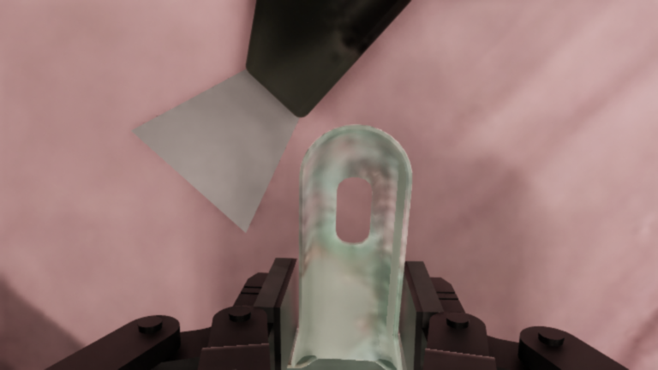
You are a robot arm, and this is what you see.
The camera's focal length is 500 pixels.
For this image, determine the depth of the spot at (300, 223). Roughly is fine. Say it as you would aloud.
fourteen centimetres
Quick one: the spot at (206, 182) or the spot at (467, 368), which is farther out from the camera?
the spot at (206, 182)
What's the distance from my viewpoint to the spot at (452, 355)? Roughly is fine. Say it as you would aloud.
nine centimetres
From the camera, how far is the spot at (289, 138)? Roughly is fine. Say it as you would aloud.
twenty-two centimetres
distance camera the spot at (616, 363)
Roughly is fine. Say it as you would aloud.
ten centimetres
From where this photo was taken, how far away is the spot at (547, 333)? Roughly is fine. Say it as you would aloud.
ten centimetres
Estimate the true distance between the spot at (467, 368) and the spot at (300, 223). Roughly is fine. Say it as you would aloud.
six centimetres
